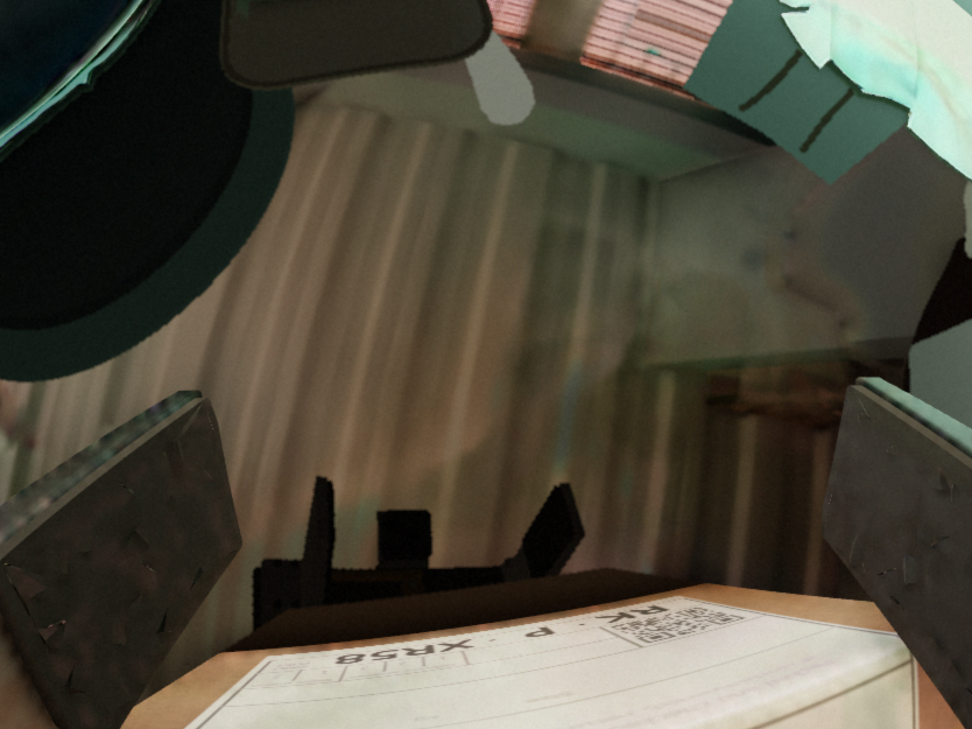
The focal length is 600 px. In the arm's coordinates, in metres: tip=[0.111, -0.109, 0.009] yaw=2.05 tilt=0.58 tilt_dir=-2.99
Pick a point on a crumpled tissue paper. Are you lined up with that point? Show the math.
Crumpled tissue paper: at (894, 39)
Spot straight below the gripper: (473, 499)
Error right in the picture ≈ 0.207 m
Error up in the picture ≈ 0.220 m
Picture right, in the arm's axes = (cos(yaw), sin(yaw)) = (cos(2.05), sin(2.05)) = (-0.461, 0.887)
Picture up, in the arm's axes = (-sin(yaw), cos(yaw)) = (-0.887, -0.461)
Move = error right · picture right + error up · picture up = 0.207 · (-0.461, 0.887) + 0.220 · (-0.887, -0.461) = (-0.291, 0.082) m
New position = tip + move = (0.111, -0.109) + (-0.291, 0.082) = (-0.180, -0.027) m
Length of the move = √((-0.291)² + 0.082²) = 0.302 m
Lined up (within 0.02 m)? 0.302 ≥ 0.02, so no
